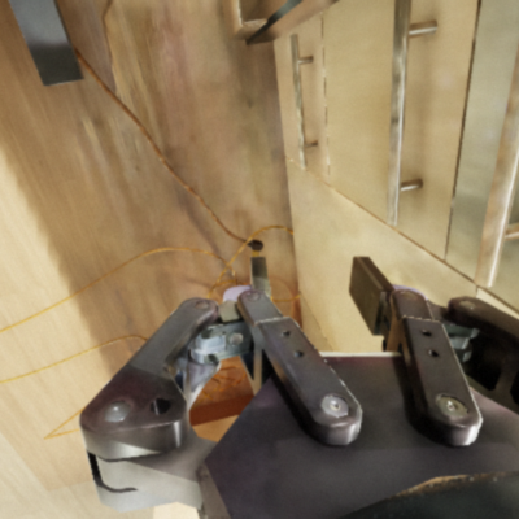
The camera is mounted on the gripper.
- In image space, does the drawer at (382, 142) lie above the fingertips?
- yes
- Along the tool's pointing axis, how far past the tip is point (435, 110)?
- 155 millimetres
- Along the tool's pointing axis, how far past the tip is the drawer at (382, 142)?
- 244 millimetres
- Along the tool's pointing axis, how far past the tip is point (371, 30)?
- 263 millimetres
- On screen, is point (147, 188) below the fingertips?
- no
